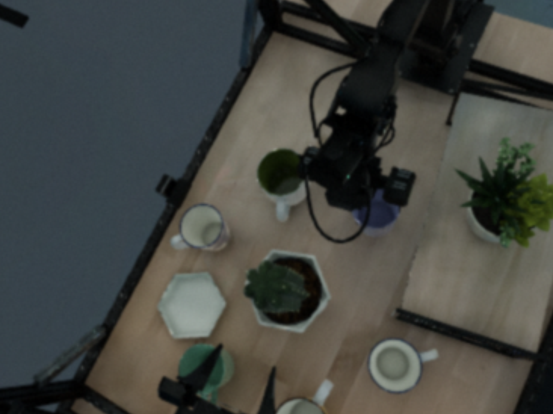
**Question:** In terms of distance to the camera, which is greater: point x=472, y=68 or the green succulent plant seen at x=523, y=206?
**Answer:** For point x=472, y=68 versus the green succulent plant seen at x=523, y=206, the deeper object is point x=472, y=68.

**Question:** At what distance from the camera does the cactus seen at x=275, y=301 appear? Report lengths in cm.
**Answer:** The estimated depth of the cactus seen at x=275, y=301 from the camera is 73.1 cm.

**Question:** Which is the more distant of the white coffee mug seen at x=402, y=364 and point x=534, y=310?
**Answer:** Between the white coffee mug seen at x=402, y=364 and point x=534, y=310, the more distant from the lens is the white coffee mug seen at x=402, y=364.

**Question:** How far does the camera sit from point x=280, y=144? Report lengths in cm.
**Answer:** Measured from the camera, point x=280, y=144 is 110.3 cm away.

